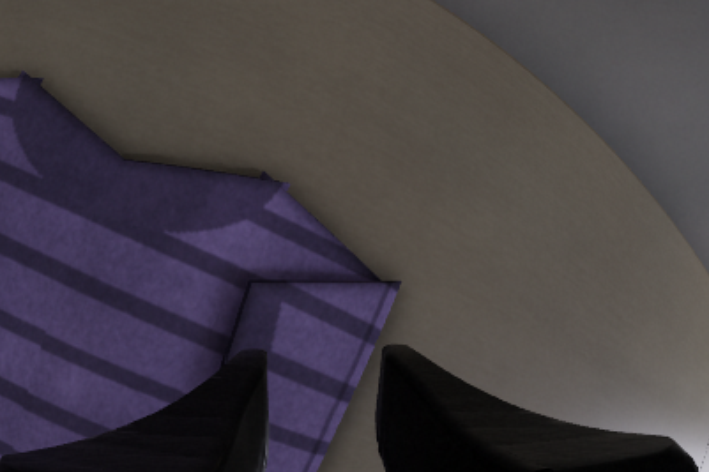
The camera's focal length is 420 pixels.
Prompt: How far the fingers are from the point at column 503, row 287 in inches?
Response: 5.8 inches

Prompt: Forward gap along the gripper's axis between gripper tips and the point at column 670, row 359 in inches?
Response: 5.8 inches

Prompt: The point at column 670, row 359 — how much sideways and how much up or down to line up in inches?
Response: right 12.9 inches, down 3.4 inches

